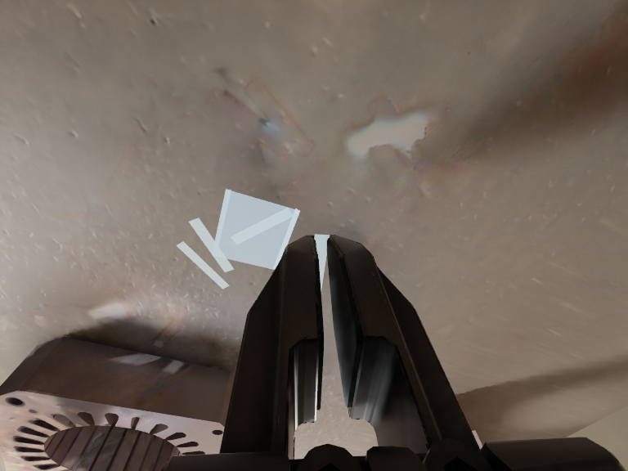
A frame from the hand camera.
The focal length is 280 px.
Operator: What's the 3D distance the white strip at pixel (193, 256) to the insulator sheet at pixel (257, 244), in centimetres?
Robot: Around 3cm
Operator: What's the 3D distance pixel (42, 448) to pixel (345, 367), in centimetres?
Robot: Around 23cm
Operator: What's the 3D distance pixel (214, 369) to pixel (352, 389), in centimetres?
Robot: Around 16cm
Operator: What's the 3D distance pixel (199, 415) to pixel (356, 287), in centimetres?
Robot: Around 16cm
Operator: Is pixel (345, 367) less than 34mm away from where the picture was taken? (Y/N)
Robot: N
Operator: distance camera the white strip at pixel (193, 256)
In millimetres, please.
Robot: Around 138mm
